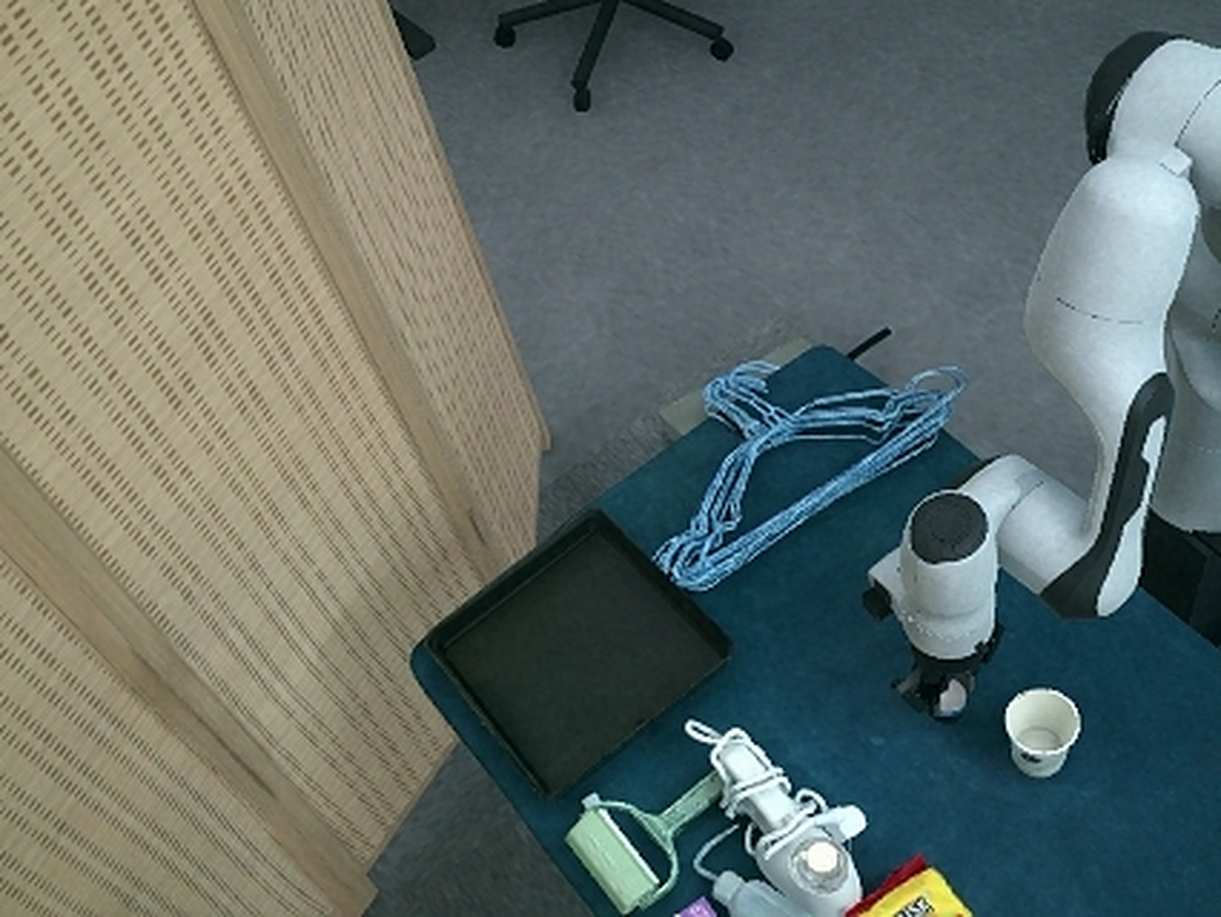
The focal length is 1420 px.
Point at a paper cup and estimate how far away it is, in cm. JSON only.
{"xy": [1047, 714], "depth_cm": 152.1}
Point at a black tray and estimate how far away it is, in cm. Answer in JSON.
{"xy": [606, 637], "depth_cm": 172.8}
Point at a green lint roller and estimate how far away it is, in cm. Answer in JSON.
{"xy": [626, 866], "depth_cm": 149.7}
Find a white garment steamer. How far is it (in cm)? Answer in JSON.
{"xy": [841, 826], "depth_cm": 146.8}
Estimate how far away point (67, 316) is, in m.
1.46
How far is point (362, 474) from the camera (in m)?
1.99
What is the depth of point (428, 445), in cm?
209.4
